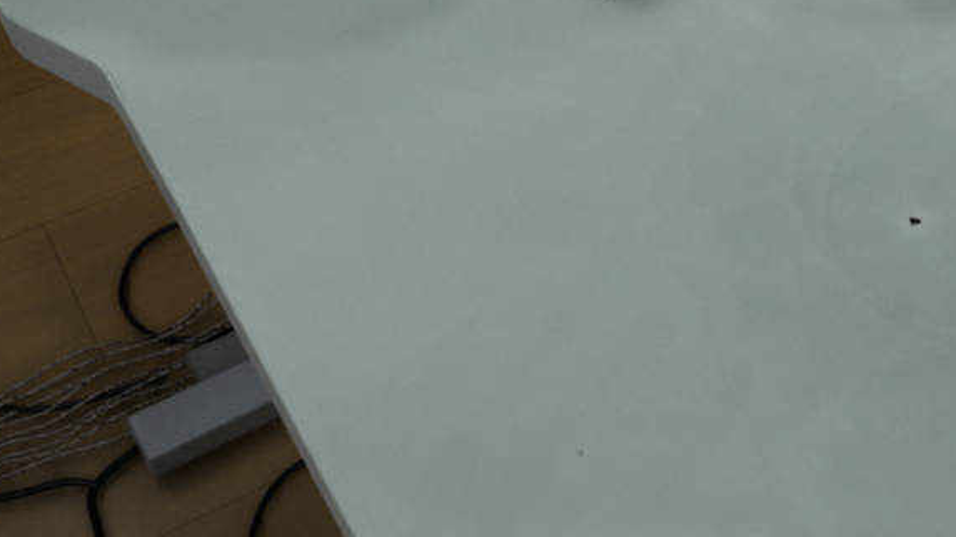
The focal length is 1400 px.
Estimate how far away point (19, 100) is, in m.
1.60
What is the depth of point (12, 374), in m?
1.36
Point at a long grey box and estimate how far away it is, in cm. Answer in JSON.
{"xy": [212, 421], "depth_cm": 128.1}
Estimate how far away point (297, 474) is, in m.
1.29
